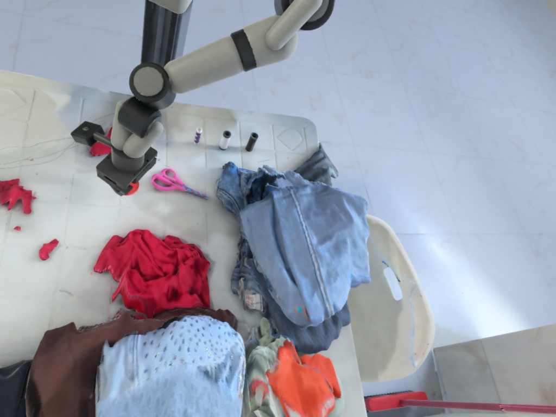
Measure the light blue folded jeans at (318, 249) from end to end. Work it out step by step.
Physical span ~ 26.6 cm
Edge pixels: (285, 187), (346, 299)
Apparent span = sqrt((346 - 285)**2 + (299 - 187)**2) = 128 px
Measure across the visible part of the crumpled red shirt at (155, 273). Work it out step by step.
Physical span ~ 18.6 cm
Edge pixels: (110, 274), (207, 273)
Apparent span = sqrt((207 - 110)**2 + (274 - 273)**2) = 97 px
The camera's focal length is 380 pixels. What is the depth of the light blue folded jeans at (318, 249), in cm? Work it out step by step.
Distance = focal length * physical span / apparent span = 380 * 26.6 / 128 = 79.0 cm
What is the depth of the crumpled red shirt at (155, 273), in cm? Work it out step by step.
Distance = focal length * physical span / apparent span = 380 * 18.6 / 97 = 72.9 cm
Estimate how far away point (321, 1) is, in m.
0.585
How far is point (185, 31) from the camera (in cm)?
114.4
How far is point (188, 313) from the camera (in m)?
0.704
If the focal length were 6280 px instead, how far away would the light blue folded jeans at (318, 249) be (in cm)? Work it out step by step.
Distance = focal length * physical span / apparent span = 6280 * 26.6 / 128 = 1305.1 cm
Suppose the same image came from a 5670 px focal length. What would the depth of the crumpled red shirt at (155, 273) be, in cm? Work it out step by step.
Distance = focal length * physical span / apparent span = 5670 * 18.6 / 97 = 1087.2 cm
